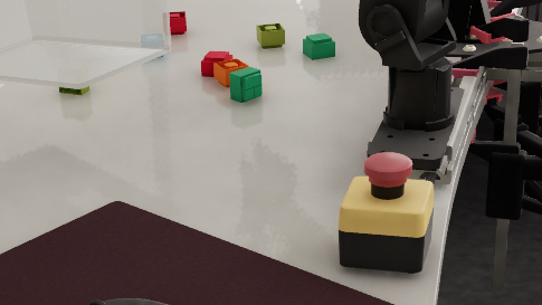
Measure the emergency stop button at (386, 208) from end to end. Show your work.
Real span: about 9.9 cm
Opposite edges: (381, 270), (392, 152)
Apparent span = sqrt((392 - 381)^2 + (270 - 152)^2) = 119 px
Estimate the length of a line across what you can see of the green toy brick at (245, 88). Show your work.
Real span: about 4.0 cm
Opposite edges: (245, 68), (246, 101)
Apparent span = sqrt((246 - 245)^2 + (101 - 68)^2) = 33 px
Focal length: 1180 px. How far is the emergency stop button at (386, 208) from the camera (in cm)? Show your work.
Depth = focal length * real span / apparent span = 1180 * 9.9 / 119 = 98.2 cm
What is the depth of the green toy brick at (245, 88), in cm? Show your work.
Depth = focal length * real span / apparent span = 1180 * 4.0 / 33 = 143.0 cm
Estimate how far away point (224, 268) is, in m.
1.01
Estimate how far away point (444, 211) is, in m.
1.09
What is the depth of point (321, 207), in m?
1.11
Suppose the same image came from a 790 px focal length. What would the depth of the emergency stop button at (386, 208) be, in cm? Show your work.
Depth = focal length * real span / apparent span = 790 * 9.9 / 119 = 65.7 cm
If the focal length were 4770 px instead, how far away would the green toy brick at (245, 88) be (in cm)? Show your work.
Depth = focal length * real span / apparent span = 4770 * 4.0 / 33 = 578.2 cm
